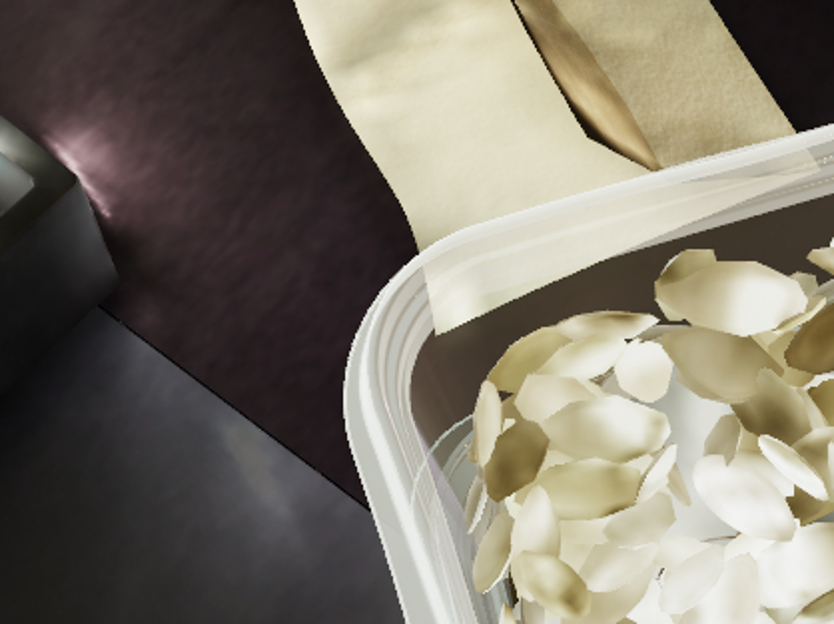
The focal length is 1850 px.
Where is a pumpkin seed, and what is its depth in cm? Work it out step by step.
Pixel: (759, 505)
Edge pixels: (698, 462), (793, 538)
Size in pixels = sqrt((793 - 698)^2 + (538 - 462)^2) = 122 px
Physical size: about 1.9 cm
Depth = focal length * physical size / size in pixels = 1850 * 1.9 / 122 = 28.8 cm
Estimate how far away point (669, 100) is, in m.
0.369
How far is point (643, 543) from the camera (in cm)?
29.6
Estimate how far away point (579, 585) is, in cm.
28.8
